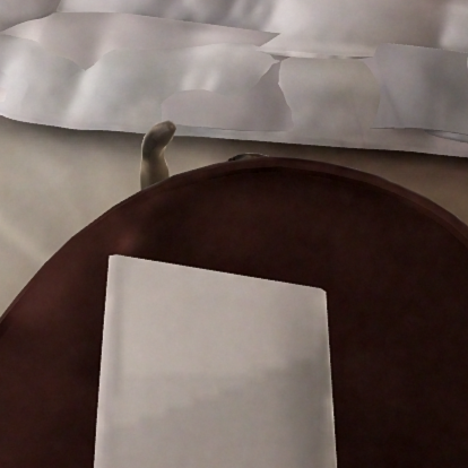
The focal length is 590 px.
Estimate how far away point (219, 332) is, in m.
0.080
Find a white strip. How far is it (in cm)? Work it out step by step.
Position in the image: (232, 447)
Edge pixels: (97, 420), (334, 433)
Size in the image = √((334 - 97)² + (433 - 420)²) = 237 px
Real size ≈ 3.1 cm
Depth = focal length × real size / size in the image = 590 × 3.1 / 237 = 7.7 cm
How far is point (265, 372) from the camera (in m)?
0.079
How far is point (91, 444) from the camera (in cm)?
14.7
